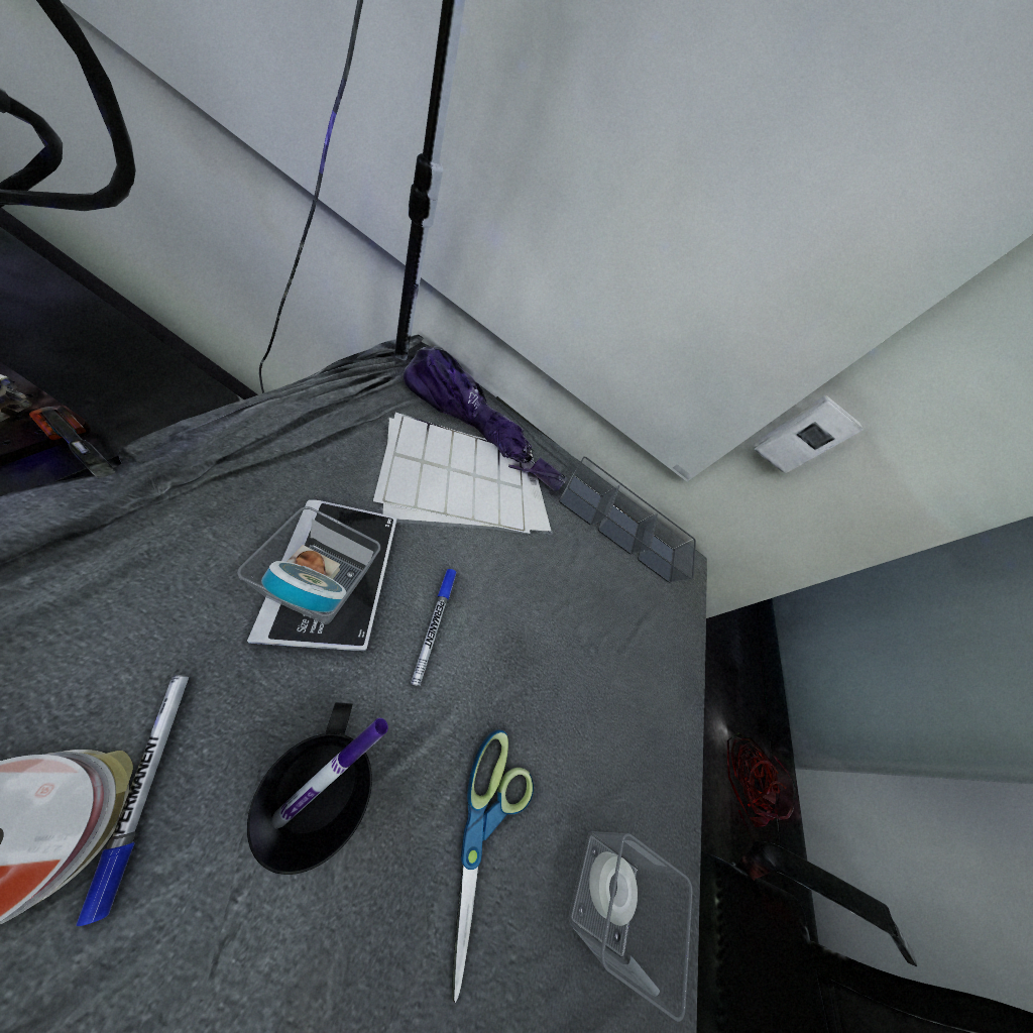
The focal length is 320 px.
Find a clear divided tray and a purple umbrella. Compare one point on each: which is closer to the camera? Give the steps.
Clear divided tray: at (639, 535), depth ≈ 74.1 cm
Purple umbrella: at (425, 372), depth ≈ 63.0 cm
Depths: 63.0 < 74.1
Closer: purple umbrella
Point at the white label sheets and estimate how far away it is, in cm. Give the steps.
Pixel: (433, 454)
Edge pixels: (384, 456), (528, 486)
Size in the image = √((528 − 384)² + (486 − 456)²) = 147 px
Real size ≈ 28.2 cm
Distance from the camera = focal length × real size / size in the image = 320 × 28.2 / 147 = 61.4 cm
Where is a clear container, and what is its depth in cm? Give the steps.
Pixel: (665, 914)
Edge pixels: (570, 922), (689, 929)
Size in the image = √((689 − 570)² + (929 − 922)²) = 119 px
Real size ≈ 12.4 cm
Distance from the camera = focal length × real size / size in the image = 320 × 12.4 / 119 = 33.3 cm
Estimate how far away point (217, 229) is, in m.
0.83
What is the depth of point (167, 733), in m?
0.30
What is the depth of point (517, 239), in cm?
55.8
